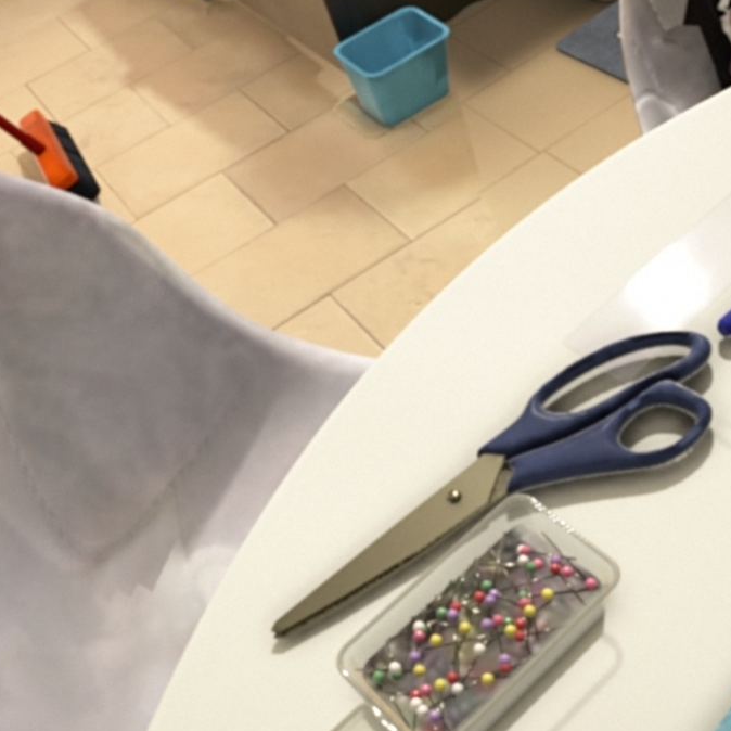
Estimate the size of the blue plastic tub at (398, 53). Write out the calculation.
True size ≈ 19.4 cm
Edges: (355, 92), (446, 40)
Size in pixels = √((446 − 355)² + (92 − 40)²) = 105 px
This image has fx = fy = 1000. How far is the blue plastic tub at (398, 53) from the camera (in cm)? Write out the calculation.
Distance from the camera = focal length × true size / size in pixels = 1000 × 19.4 / 105 = 184.8 cm
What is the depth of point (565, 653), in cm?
34.0
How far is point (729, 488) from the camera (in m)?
0.366
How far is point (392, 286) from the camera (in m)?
1.602
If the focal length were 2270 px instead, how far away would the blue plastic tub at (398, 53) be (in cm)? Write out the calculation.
Distance from the camera = focal length × true size / size in pixels = 2270 × 19.4 / 105 = 419.4 cm
